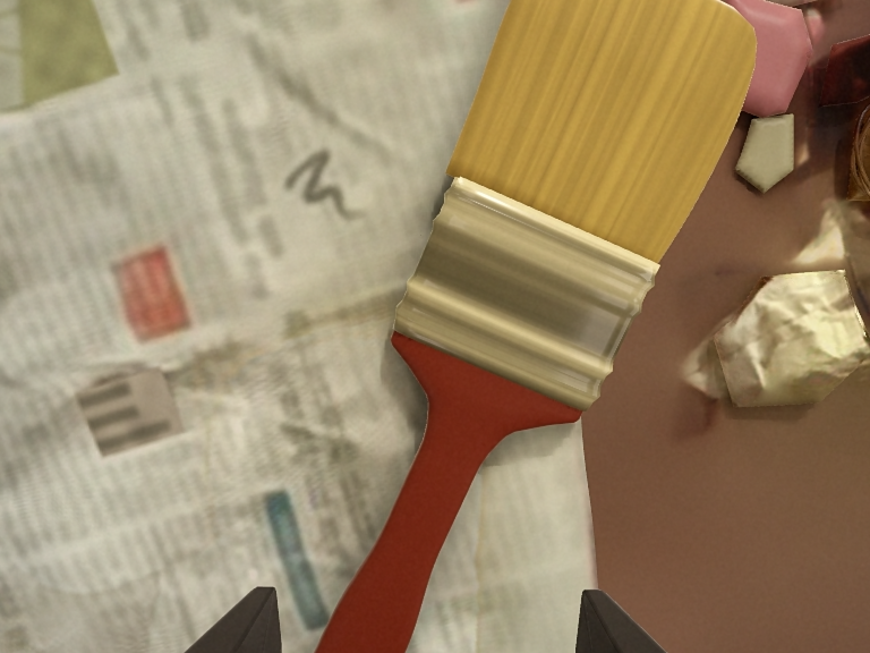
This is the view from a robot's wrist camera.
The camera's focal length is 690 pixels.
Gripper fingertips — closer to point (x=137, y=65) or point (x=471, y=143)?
Point (x=471, y=143).
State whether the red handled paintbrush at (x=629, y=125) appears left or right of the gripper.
Right.
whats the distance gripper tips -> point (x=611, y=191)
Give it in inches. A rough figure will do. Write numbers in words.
Four inches.
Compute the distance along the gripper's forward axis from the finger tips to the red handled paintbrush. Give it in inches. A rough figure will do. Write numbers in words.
Three inches.
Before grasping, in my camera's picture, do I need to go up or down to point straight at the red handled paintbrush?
Up.
